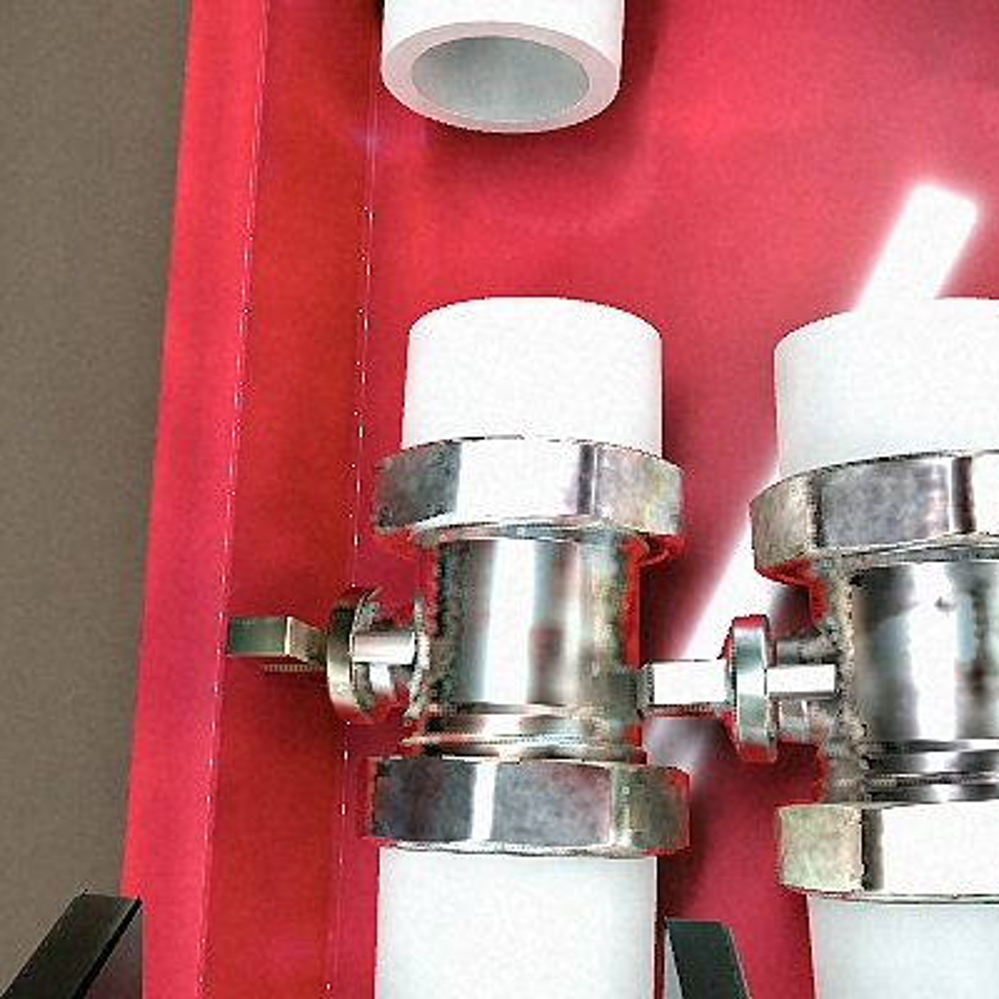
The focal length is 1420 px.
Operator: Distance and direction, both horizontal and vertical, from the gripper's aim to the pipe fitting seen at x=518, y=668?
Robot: Right 1.1 cm, then up 2.5 cm.
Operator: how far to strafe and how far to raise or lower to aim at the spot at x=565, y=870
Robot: Right 1.8 cm, then up 0.0 cm.
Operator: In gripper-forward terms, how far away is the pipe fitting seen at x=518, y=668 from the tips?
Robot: 4.4 cm.
